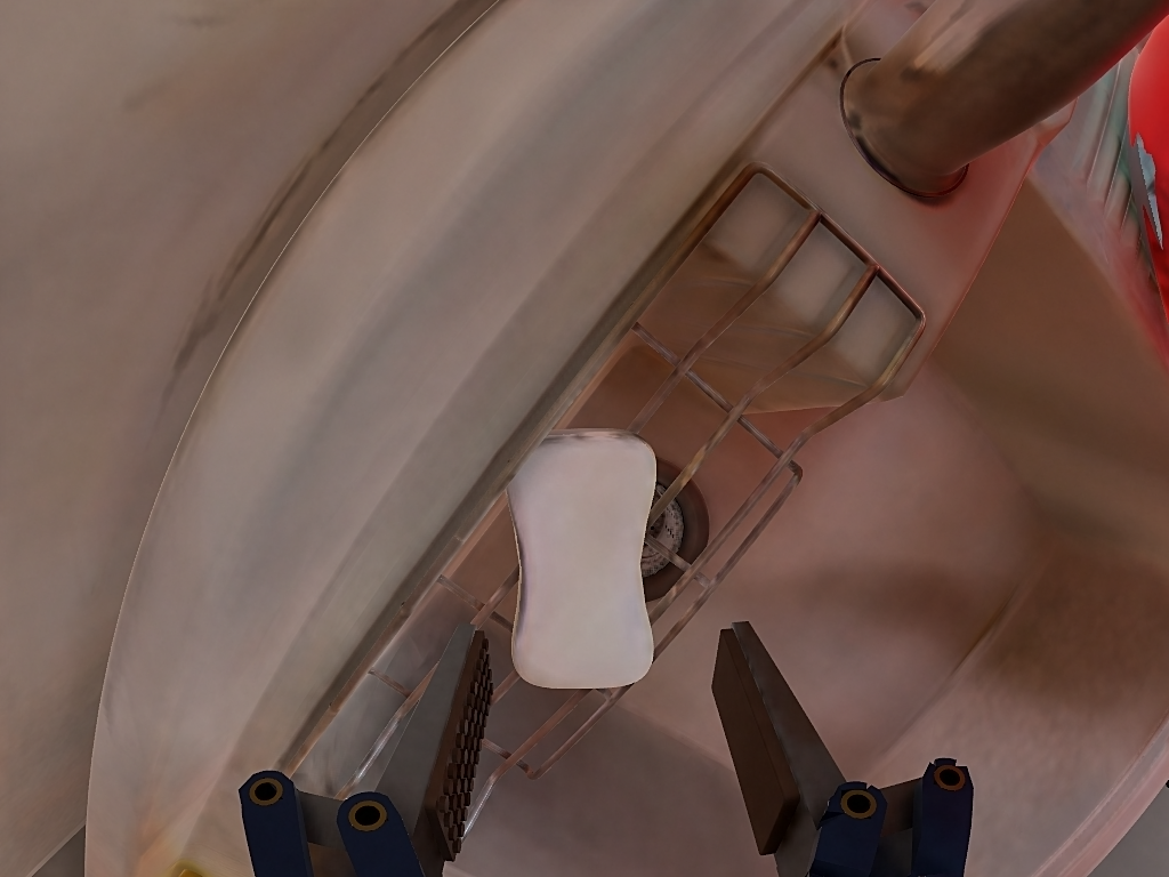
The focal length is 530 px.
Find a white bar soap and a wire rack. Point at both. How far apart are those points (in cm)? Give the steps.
White bar soap: at (579, 546), depth ~ 16.3 cm
Wire rack: at (589, 368), depth ~ 14.4 cm
Gap across the image ~ 5.3 cm
Depth gap = 16.3 - 14.4 = 1.9 cm
Distance = sqrt(gap across the image**2 + depth gap**2) = sqrt(5.3**2 + 1.9**2) = 5.6 cm
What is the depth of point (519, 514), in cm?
16.1
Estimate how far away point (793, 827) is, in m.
0.069
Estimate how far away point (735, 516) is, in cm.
17.8
